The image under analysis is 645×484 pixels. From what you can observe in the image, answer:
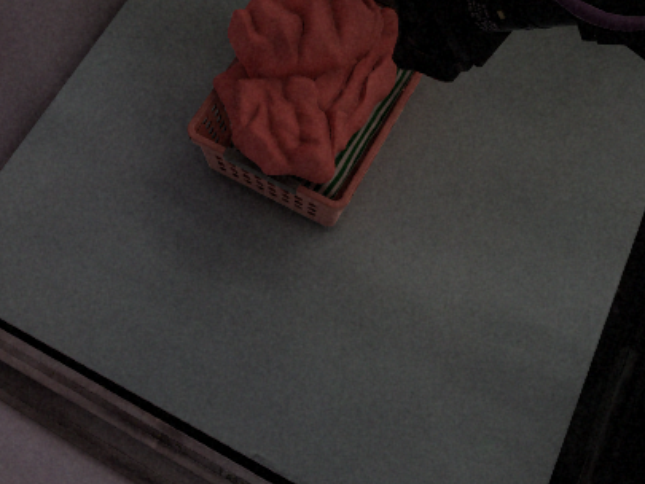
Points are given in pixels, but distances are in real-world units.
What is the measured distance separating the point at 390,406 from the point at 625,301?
0.29m

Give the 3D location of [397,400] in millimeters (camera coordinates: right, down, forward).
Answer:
(77, 165, 784)

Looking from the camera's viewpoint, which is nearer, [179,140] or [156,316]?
[156,316]

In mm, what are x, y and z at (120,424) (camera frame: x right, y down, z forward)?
(-217, 196, 778)

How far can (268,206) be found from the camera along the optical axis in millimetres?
860

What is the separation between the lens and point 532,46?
3.134 ft

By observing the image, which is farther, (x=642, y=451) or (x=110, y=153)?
(x=110, y=153)

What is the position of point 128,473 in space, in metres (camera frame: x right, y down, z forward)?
(-0.211, 0.251, 0.789)

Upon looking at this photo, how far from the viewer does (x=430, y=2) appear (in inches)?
21.12

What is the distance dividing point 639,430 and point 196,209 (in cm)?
51.8

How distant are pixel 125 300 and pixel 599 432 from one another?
51.8cm

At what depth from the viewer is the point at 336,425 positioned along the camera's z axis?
30.37 inches

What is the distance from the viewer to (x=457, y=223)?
861 millimetres

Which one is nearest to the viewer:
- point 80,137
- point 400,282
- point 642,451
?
point 642,451

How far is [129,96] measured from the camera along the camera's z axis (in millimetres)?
910

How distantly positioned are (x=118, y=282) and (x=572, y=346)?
1.643 ft

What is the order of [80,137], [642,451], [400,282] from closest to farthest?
[642,451] < [400,282] < [80,137]

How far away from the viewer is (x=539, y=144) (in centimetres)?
90.3

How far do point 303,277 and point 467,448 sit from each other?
246mm

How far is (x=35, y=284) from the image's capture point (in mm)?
814

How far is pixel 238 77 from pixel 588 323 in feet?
1.53

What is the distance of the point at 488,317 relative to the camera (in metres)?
0.82

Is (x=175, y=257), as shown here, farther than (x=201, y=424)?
Yes
